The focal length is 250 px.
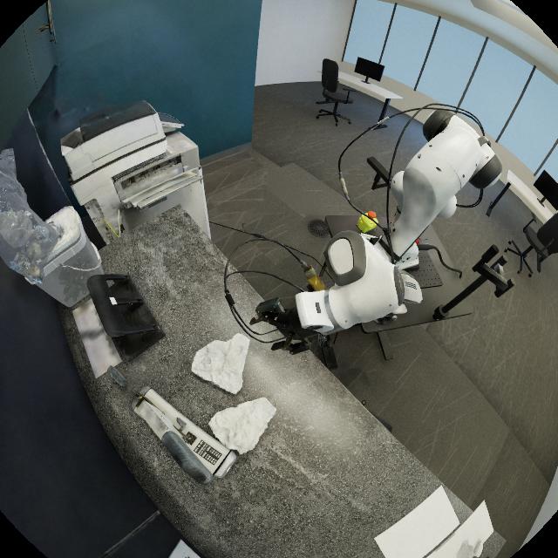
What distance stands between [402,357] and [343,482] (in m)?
1.307

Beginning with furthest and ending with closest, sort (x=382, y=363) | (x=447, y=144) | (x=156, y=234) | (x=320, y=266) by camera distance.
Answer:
(x=320, y=266) > (x=382, y=363) > (x=156, y=234) > (x=447, y=144)

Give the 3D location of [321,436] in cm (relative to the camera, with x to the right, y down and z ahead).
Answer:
(11.3, 41.9, 56.8)

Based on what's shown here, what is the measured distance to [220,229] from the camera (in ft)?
6.719

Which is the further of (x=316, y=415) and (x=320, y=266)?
(x=320, y=266)

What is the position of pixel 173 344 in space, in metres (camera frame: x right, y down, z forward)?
(-0.306, 0.190, 0.660)

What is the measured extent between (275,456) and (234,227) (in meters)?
1.828

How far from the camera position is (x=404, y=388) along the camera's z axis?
1.470 metres

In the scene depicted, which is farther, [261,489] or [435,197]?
[261,489]

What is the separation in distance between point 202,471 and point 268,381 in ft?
1.072

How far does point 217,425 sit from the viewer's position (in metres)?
0.529

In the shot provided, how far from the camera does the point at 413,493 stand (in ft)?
1.531

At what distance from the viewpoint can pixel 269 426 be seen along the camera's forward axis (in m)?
0.572

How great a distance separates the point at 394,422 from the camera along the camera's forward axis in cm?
134.2

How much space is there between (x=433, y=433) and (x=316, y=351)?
1.089m

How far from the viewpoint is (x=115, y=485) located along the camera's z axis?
0.342m

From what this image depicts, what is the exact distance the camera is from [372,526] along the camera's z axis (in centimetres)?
41.6
